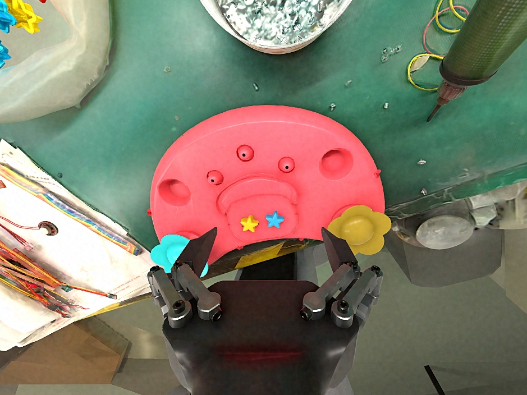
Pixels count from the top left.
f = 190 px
1. Work out how far left or right pixel <136, 248> is from the claw. In inches, please. Tell me briefly.
8 inches to the left, approximately.
2. How far off is pixel <293, 61> from the hand's fingertips in inches? Tell me briefly.
My estimate: 7 inches.
3. What's the vertical misalignment between the gripper heading and pixel <136, 248>, seen in the wrist cam in inches? Answer in a sentence.
Pixel <136, 248> is 3 inches down.
4. Along the line the hand is pointing, how far ahead of the fingertips does pixel <136, 248> lie in inches? Tell me briefly.
Roughly 3 inches ahead of the tips.
